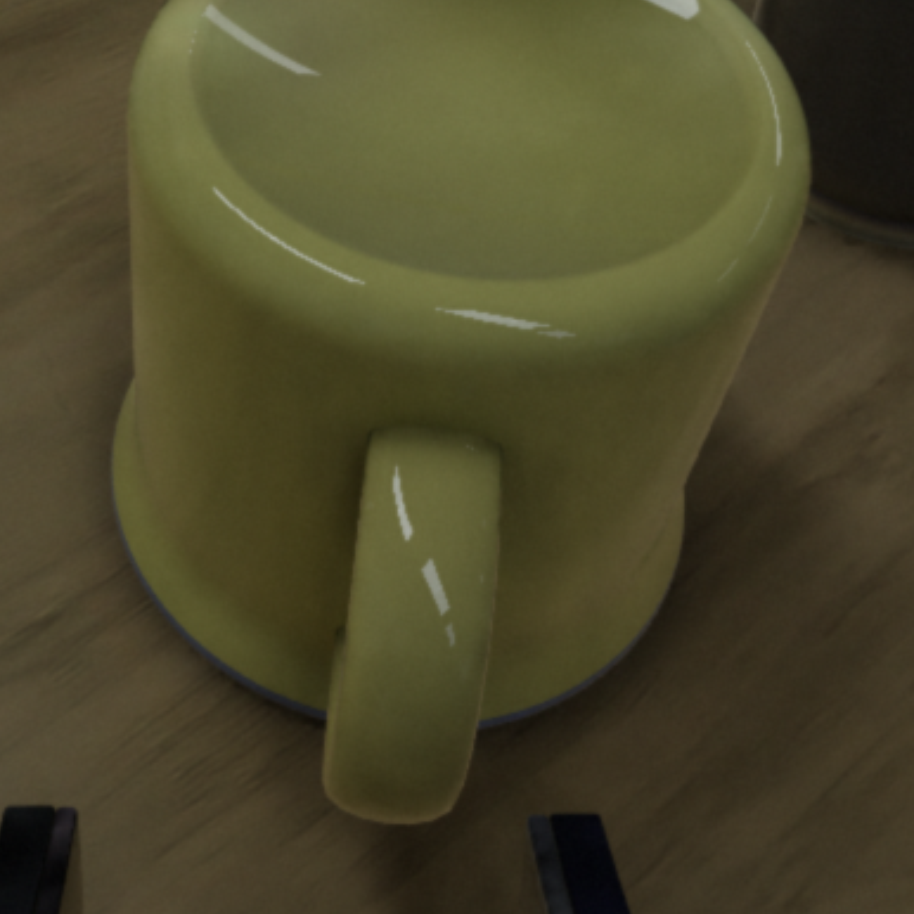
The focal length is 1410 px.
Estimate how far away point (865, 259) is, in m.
0.275
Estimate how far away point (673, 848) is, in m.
0.200
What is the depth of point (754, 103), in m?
0.170
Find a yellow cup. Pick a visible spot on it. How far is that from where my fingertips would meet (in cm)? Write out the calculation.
Where the fingertips would meet: pixel (299, 872), depth ≈ 14.1 cm
Yellow cup: pixel (396, 235), depth ≈ 15.6 cm
Forward = object depth − fingertip depth = 15.6 − 14.1 = 1.5 cm
Right of the fingertips ≈ 1.1 cm
Down from the fingertips ≈ -6.5 cm
Straight-line distance = √(forward² + right² + down²) = √(1.5² + 1.1² + (-6.5)²) = 6.8 cm
